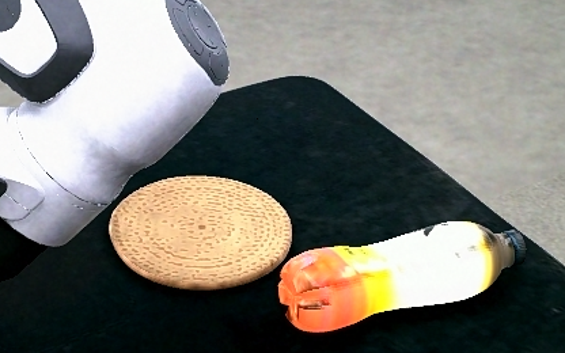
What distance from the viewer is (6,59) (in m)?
1.104

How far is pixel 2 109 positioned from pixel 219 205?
0.405 m

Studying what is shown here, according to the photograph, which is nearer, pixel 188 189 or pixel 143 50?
pixel 143 50

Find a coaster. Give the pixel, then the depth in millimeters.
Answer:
(182, 243), 1486 millimeters

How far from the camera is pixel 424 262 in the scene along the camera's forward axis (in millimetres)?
1409

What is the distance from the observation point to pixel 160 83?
1.091 meters

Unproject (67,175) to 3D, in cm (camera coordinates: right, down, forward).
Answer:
(-13.7, 0.0, 112.1)

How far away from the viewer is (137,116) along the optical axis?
43.30 inches

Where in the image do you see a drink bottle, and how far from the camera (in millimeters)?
[435, 270], 1411 millimeters

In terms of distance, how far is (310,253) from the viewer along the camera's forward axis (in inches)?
55.03

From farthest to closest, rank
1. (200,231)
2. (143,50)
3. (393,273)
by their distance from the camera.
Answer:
(200,231)
(393,273)
(143,50)

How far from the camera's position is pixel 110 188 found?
114.1cm

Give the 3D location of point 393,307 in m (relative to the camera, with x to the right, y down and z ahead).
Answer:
(0.089, 0.106, 1.417)

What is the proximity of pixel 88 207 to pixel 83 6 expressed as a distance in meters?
0.133

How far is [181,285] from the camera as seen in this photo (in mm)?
1446

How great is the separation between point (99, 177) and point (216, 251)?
1.187 feet

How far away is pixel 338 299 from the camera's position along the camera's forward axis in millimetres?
1378

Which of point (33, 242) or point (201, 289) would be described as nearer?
point (33, 242)

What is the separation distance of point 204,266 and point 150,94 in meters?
0.389
